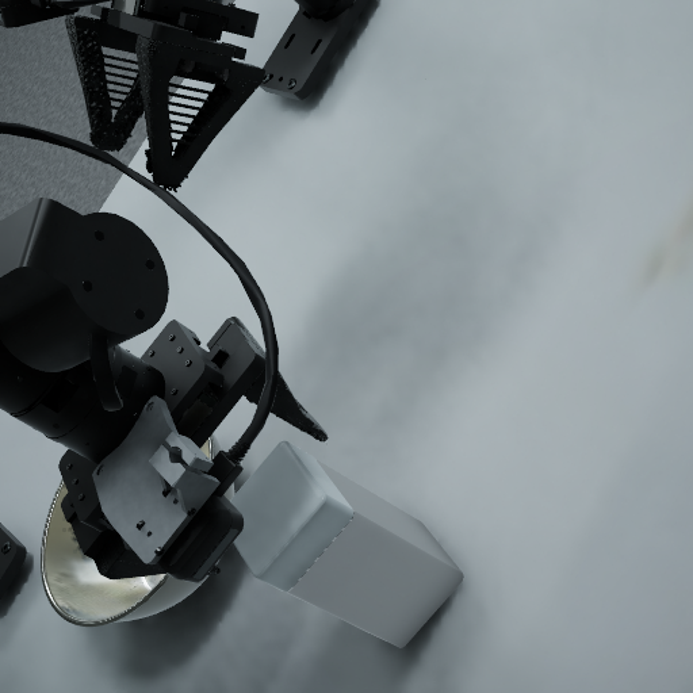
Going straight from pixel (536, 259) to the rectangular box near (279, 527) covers 26.3 cm.
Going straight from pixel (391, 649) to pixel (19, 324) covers 32.8 cm.
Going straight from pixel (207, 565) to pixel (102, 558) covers 8.6 cm.
